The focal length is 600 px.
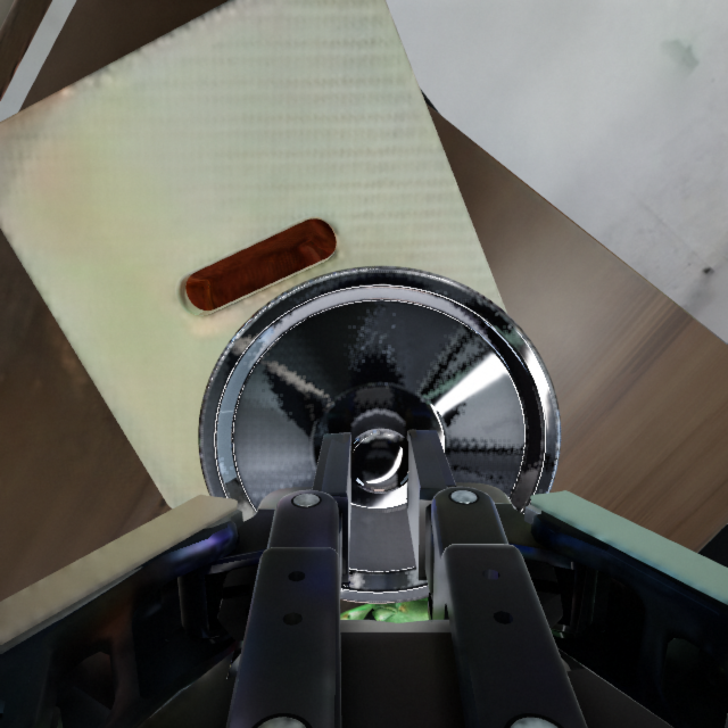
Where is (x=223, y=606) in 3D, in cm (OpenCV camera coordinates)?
(-2.5, 4.3, 10.6)

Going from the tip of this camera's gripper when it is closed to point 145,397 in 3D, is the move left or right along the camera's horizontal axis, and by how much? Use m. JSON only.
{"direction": "left", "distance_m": 0.085}

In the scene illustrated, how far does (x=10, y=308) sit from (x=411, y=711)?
0.331 meters

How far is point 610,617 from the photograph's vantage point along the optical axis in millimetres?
110

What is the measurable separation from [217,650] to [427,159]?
0.509 feet

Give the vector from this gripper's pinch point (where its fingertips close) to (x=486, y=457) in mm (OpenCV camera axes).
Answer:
(29, -1, 5)

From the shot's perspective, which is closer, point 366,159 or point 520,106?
point 366,159

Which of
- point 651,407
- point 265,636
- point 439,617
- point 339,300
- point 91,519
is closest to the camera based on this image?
point 265,636

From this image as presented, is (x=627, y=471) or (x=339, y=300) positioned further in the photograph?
(x=627, y=471)

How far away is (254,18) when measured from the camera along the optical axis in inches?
7.32

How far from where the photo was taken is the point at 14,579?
37.5 cm

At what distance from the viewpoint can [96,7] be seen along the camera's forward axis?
285 millimetres

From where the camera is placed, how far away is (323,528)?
10.5 cm

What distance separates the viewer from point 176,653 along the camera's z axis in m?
0.109

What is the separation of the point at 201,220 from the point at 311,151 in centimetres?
4.3

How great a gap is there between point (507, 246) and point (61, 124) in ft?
0.691

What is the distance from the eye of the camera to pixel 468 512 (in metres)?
0.109

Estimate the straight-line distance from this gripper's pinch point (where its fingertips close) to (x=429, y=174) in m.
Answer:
0.099

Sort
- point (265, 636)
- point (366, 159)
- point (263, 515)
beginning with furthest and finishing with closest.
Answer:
point (366, 159) > point (263, 515) > point (265, 636)

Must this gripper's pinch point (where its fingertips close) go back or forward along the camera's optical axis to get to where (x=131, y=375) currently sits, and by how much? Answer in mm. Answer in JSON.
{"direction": "forward", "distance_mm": 59}

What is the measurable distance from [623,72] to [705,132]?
0.547 feet

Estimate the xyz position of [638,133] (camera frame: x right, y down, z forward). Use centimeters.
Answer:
(44.0, -36.9, 96.4)

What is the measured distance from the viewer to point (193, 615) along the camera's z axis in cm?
10.7

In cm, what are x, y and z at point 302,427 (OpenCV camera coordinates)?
(-1.7, 1.7, 16.2)

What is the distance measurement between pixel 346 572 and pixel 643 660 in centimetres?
5.7

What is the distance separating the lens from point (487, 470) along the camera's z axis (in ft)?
0.549

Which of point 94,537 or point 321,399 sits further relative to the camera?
point 94,537
